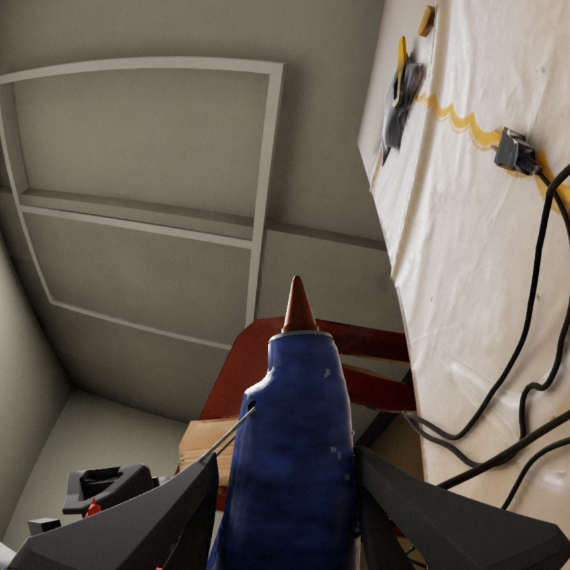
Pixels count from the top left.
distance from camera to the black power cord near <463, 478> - 0.103 meters.
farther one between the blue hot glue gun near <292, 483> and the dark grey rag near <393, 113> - The dark grey rag.
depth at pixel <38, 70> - 0.932 meters.
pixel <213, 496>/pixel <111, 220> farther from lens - Pixel <111, 220>.
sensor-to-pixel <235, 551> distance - 0.079 meters.
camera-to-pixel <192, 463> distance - 0.089 meters.
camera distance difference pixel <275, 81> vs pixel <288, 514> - 0.880 meters.
